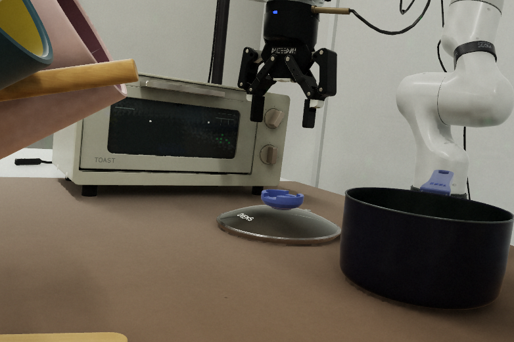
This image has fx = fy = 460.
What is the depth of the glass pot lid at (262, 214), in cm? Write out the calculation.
Actual size ≈ 14.7 cm
Edge pixels: (224, 212), (328, 220)
Size in pixels = √((328 − 224)² + (220 − 212)²) = 104 px
Depth = focal length × actual size ÷ size in pixels = 460 × 14.7 ÷ 104 = 65.0 cm
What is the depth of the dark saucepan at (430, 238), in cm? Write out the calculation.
Actual size ≈ 15.5 cm
Edge pixels: (341, 229), (509, 246)
Size in pixels = √((509 − 341)² + (246 − 229)²) = 169 px
Depth = focal length × actual size ÷ size in pixels = 460 × 15.5 ÷ 169 = 42.2 cm
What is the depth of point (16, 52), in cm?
11.2
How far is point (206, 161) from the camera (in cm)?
78.4
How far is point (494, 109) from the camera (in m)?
0.86
